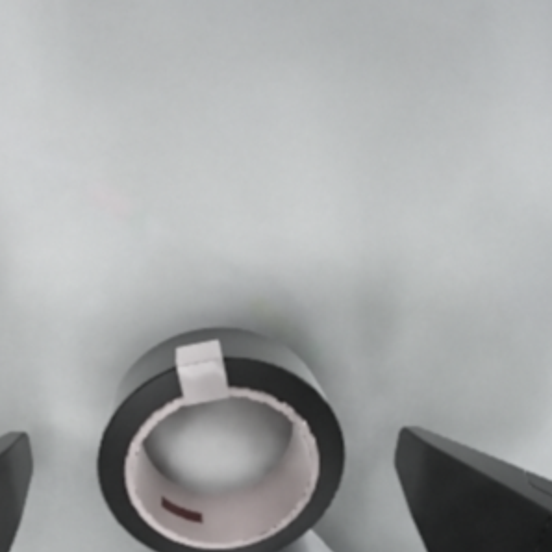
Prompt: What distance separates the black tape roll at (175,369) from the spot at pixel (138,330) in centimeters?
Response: about 2.2 centimeters

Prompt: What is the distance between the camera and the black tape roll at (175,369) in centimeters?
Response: about 9.2 centimeters

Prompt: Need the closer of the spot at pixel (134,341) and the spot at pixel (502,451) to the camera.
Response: the spot at pixel (134,341)

